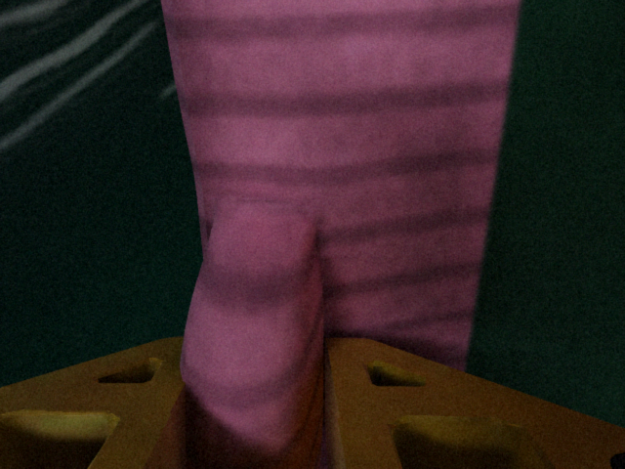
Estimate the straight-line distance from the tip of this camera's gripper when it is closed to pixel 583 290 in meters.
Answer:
0.039

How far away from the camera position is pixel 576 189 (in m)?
0.080

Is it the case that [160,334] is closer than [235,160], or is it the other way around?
[235,160]

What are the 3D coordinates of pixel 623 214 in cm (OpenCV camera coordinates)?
(3.5, -0.2, 8.3)

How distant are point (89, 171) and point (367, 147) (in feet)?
0.361

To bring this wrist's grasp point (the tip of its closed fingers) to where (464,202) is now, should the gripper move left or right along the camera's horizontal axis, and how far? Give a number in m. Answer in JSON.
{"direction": "right", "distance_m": 0.021}

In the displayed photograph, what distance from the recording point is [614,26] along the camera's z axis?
70mm

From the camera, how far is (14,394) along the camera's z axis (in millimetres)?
67

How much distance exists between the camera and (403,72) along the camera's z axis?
2.69 inches

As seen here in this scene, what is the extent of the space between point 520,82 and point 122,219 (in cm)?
12.9

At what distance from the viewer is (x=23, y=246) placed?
15.6 cm

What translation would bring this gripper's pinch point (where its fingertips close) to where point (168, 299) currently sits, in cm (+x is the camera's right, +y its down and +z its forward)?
(-3.5, 0.2, 12.4)

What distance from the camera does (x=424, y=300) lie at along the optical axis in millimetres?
84

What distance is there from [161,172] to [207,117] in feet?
0.404

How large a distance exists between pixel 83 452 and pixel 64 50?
10.5 centimetres

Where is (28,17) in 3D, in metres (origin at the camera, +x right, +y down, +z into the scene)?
(-0.053, -0.041, 0.140)

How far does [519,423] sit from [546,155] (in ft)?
0.095

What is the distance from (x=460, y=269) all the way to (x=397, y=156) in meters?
0.017

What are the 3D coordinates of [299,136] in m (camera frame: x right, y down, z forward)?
(-0.001, -0.009, 0.070)

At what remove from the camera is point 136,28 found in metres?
0.165

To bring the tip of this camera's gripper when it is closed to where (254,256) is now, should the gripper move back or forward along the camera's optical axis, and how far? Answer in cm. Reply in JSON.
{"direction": "back", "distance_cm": 1.7}

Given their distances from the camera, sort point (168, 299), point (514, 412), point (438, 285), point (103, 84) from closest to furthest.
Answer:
point (514, 412)
point (438, 285)
point (103, 84)
point (168, 299)

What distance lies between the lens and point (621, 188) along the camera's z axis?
3.18 inches

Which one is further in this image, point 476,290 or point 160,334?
point 160,334

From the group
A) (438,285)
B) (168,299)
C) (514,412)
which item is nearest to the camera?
(514,412)

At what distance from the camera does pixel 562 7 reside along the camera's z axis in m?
0.068

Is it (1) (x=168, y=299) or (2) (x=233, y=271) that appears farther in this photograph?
(1) (x=168, y=299)
